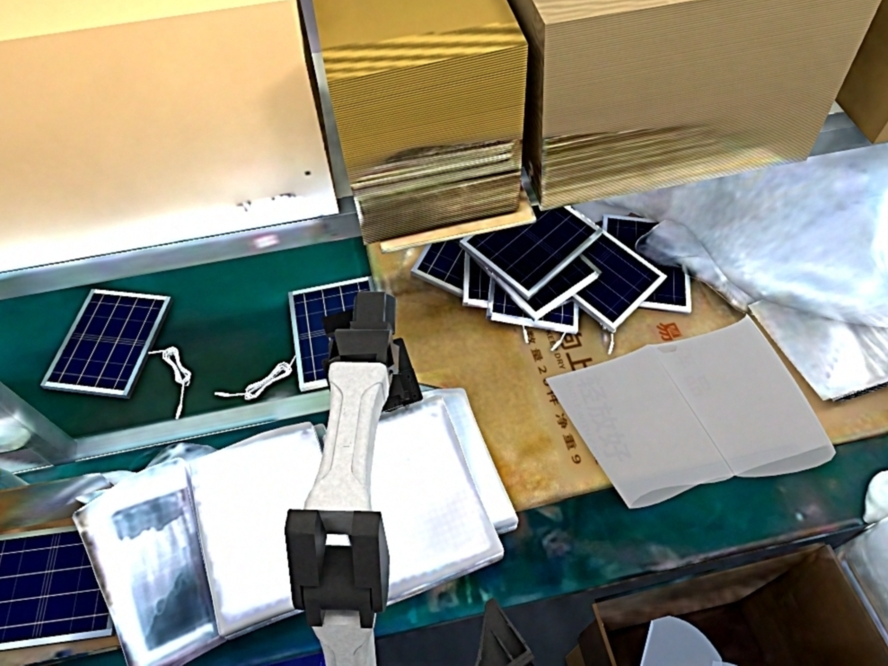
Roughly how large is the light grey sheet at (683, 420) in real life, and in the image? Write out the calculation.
True span ≈ 38.1 cm
Edges: (589, 449), (798, 385)
Apparent span = √((798 − 589)² + (449 − 385)²) = 219 px
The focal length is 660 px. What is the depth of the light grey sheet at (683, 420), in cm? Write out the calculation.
Distance from the camera = focal length × true span ÷ apparent span = 660 × 38.1 ÷ 219 = 114.8 cm
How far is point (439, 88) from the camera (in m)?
0.656
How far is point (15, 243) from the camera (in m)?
0.772
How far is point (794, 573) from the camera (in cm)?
112.0
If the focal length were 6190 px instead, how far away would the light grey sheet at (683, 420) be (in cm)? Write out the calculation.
Distance from the camera = focal length × true span ÷ apparent span = 6190 × 38.1 ÷ 219 = 1076.9 cm
